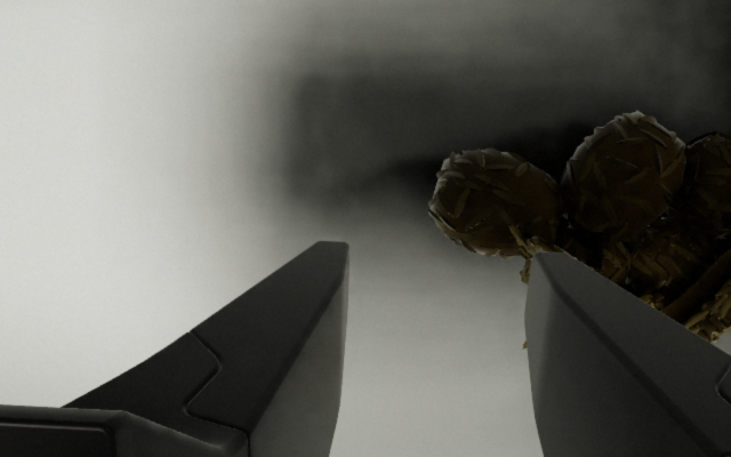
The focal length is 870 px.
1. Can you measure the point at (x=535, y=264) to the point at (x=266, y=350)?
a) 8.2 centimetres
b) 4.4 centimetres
b) 4.4 centimetres
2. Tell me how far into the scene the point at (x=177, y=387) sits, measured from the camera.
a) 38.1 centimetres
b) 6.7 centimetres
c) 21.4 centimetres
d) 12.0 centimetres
b) 6.7 centimetres
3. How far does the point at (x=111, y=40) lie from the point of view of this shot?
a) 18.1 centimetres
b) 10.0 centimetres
a) 18.1 centimetres
